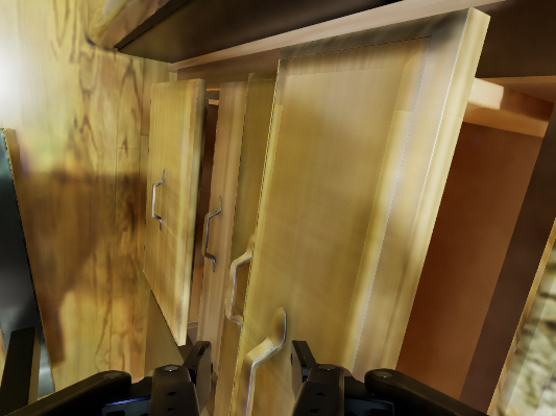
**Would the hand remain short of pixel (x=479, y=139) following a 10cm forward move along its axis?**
yep

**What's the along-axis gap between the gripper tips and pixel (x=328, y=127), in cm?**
around 0.9cm

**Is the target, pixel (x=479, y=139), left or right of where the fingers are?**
right

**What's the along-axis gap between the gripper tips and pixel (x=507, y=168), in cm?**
around 20.6cm

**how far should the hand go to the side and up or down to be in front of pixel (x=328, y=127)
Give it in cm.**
right 4.0cm, up 11.8cm

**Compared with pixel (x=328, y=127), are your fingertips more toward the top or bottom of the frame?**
bottom

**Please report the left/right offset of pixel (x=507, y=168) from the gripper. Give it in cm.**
right 27.9cm

